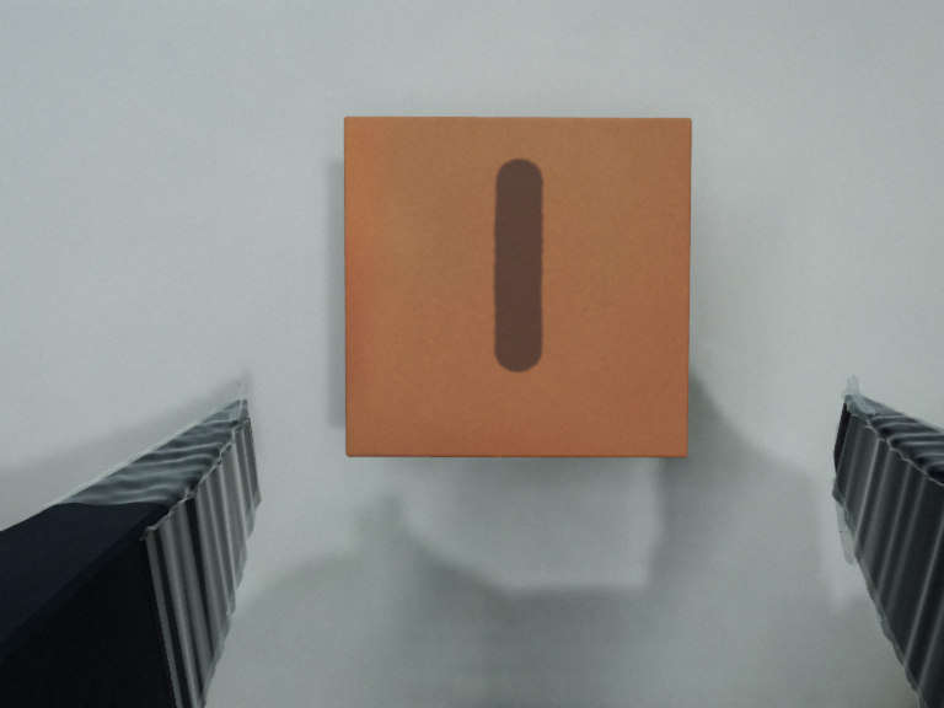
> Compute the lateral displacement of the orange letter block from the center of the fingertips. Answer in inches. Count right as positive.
0.2
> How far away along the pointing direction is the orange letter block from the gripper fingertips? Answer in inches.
0.6
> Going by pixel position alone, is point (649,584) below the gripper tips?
yes
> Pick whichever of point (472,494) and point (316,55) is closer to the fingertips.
point (472,494)
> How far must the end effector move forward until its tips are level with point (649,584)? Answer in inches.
1.4
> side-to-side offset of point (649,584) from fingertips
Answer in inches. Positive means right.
0.9
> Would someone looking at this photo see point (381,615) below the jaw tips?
yes
